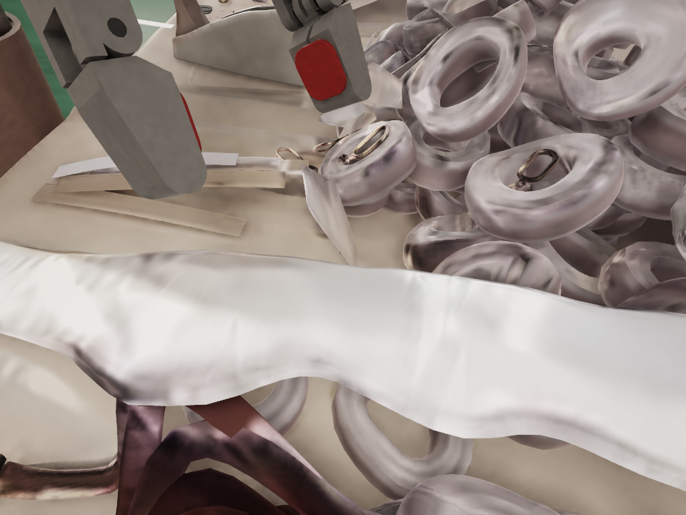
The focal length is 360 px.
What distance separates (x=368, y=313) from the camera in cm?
20.4

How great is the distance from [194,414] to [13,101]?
0.443 m

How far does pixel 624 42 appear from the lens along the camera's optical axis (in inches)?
10.38

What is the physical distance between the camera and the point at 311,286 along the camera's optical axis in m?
0.215

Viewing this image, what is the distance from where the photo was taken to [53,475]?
0.183 meters

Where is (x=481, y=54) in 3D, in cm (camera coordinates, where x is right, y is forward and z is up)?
(10.4, 27.9, 15.4)

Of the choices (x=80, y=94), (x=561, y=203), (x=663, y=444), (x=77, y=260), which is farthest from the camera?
(x=77, y=260)

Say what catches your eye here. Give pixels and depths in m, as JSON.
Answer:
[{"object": "long white plastic strip", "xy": [404, 352], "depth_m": 0.189}, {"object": "strap coil", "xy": [388, 157], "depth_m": 0.283}, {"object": "beige flat strip", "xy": [155, 213], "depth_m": 0.328}]

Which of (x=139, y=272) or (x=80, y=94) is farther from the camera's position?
(x=139, y=272)

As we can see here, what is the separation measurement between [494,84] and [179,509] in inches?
12.16

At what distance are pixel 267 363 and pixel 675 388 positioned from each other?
19.3 cm

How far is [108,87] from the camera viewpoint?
118mm

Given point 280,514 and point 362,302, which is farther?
point 362,302

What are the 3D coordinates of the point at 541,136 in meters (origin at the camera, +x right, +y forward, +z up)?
(0.149, 0.280, 0.091)

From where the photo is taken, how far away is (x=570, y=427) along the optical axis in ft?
0.552

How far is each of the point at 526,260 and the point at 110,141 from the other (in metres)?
0.210

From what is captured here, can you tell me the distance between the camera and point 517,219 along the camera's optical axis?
22.5 cm

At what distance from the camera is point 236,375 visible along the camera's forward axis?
18.4 centimetres
